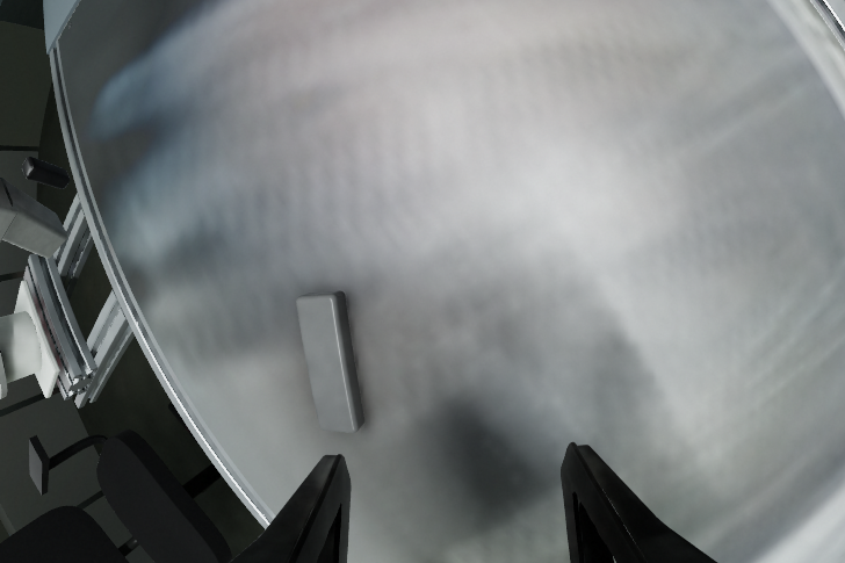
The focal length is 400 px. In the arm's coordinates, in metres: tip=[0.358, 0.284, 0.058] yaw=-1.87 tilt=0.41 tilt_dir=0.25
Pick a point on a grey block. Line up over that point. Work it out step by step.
Grey block: pixel (330, 319)
Spot straight below the gripper: (496, 355)
Error right in the image ≈ -0.079 m
Error up in the image ≈ 0.019 m
Image right, in the arm's axes = (cos(yaw), sin(yaw)) = (cos(-1.87), sin(-1.87)) = (-0.295, -0.956)
Image up, in the arm's axes = (-sin(yaw), cos(yaw)) = (0.956, -0.295)
Move = error right · image right + error up · image up = -0.079 · (-0.295, -0.956) + 0.019 · (0.956, -0.295) = (0.041, 0.070) m
Goal = tip + move = (0.358, 0.284) + (0.041, 0.070) = (0.399, 0.354) m
Length of the move = √(0.041² + 0.070²) = 0.081 m
Lined up before the move (within 0.02 m)? 0.081 ≥ 0.02, so no
